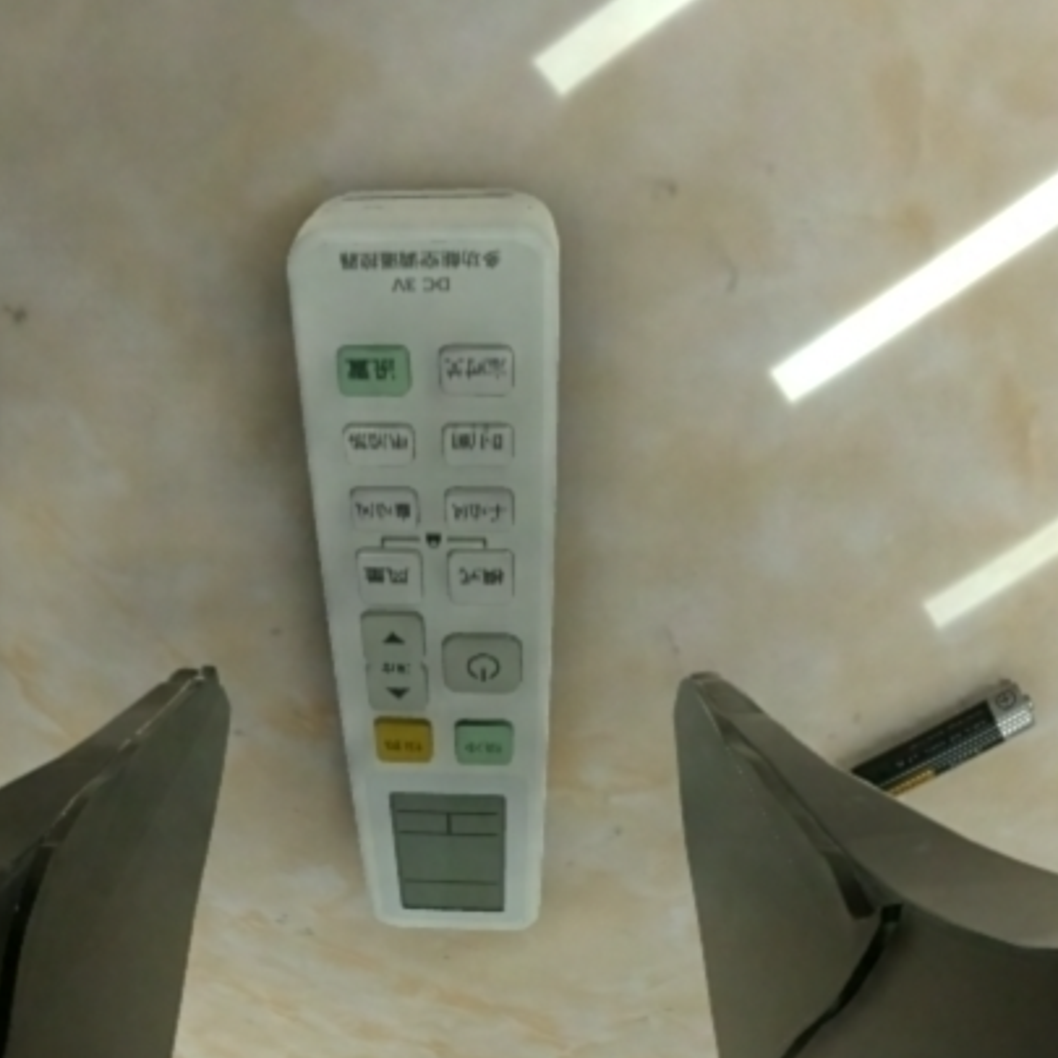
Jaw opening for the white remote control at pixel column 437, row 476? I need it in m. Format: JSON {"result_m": 0.035}
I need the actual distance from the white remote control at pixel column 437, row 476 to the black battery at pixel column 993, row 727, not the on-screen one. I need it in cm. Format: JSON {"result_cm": 12.4}
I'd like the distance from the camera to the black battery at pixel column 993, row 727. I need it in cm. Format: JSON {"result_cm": 17.8}
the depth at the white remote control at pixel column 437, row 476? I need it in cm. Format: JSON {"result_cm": 14.5}
